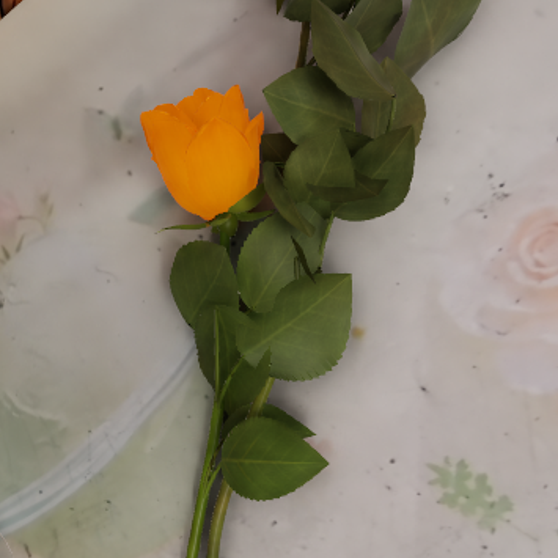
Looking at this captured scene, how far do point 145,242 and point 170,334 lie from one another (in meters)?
0.056

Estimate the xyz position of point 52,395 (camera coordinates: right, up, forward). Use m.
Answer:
(-0.133, -0.068, 0.234)

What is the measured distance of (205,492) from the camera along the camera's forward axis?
0.653 ft

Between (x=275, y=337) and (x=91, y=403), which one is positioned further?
(x=91, y=403)

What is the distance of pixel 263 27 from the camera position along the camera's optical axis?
0.273m

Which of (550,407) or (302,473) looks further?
(550,407)

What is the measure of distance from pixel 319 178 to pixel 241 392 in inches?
3.91

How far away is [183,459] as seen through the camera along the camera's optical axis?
0.702 feet

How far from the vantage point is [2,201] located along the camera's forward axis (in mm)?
274

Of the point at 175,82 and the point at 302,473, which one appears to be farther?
the point at 175,82

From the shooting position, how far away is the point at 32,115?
0.941 feet

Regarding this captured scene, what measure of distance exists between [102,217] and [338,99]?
0.143 metres

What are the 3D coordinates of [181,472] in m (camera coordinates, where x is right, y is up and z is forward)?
(-0.051, -0.101, 0.212)

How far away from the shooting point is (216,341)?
8.15 inches

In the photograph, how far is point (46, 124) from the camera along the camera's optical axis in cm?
28.3

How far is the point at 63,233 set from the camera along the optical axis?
0.854 feet

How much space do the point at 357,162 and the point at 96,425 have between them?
0.184m
